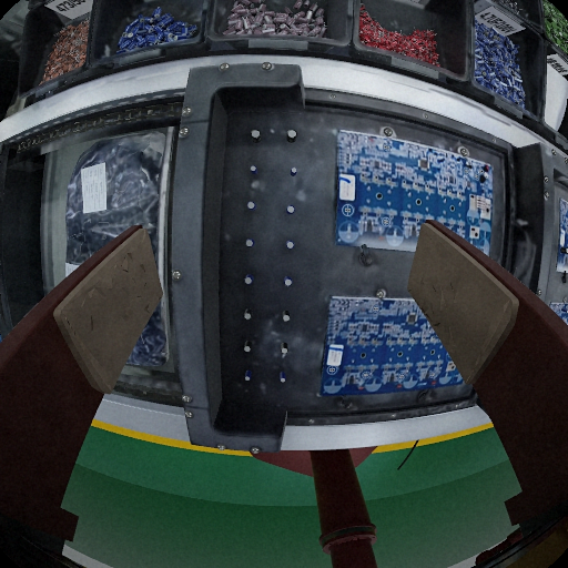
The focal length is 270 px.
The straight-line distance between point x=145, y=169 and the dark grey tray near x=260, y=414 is 293 millimetres.
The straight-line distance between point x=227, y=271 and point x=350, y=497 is 666 millimetres.
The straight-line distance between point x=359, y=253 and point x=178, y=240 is 137 millimetres.
